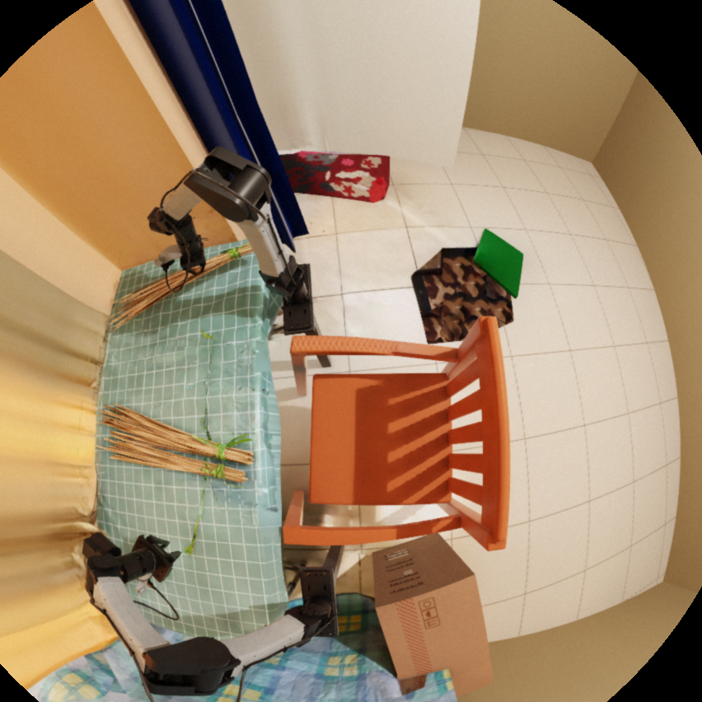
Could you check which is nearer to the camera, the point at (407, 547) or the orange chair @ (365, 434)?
The orange chair @ (365, 434) is the nearer one.
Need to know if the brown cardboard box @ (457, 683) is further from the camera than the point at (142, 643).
yes
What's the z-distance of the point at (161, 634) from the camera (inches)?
Roughly 20.9 inches from the viewpoint.
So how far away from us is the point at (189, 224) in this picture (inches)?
The depth is 23.7 inches.
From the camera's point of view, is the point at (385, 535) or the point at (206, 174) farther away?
The farther one is the point at (385, 535).
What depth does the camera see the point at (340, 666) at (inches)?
Its depth is about 23.8 inches.
